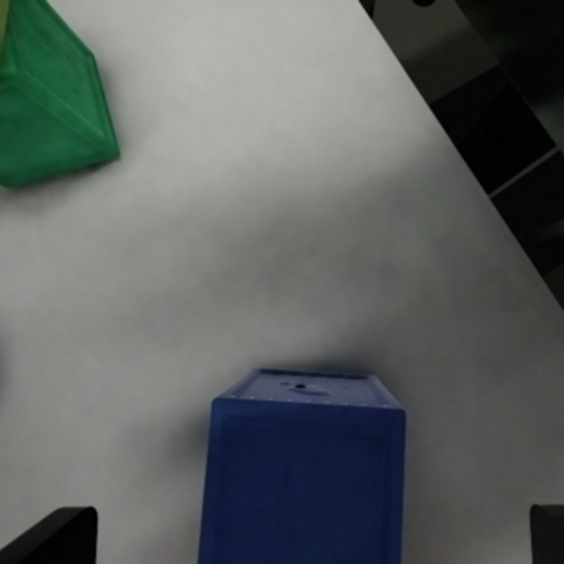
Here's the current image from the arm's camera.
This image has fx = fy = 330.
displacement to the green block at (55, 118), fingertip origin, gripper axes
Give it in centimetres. 9.8 cm to the left, 12.0 cm up, 3.3 cm forward
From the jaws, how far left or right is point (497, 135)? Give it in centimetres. 17.2 cm to the right
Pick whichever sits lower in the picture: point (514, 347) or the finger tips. the finger tips
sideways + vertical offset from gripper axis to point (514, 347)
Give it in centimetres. 8.6 cm to the right, 3.3 cm up
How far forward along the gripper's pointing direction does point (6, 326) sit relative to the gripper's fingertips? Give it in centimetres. ~6.4 cm
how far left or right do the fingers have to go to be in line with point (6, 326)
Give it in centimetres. 13.9 cm to the left
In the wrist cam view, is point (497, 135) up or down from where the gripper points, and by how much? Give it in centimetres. 22.0 cm up
